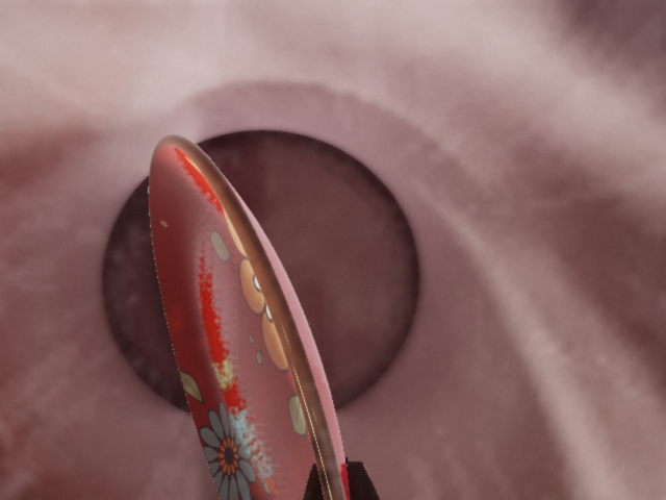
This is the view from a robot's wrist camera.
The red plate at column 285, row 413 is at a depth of 11 cm.
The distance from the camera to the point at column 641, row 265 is 9 cm.
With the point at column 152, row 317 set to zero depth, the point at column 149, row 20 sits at -15 cm.
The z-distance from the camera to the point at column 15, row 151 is 10 cm.
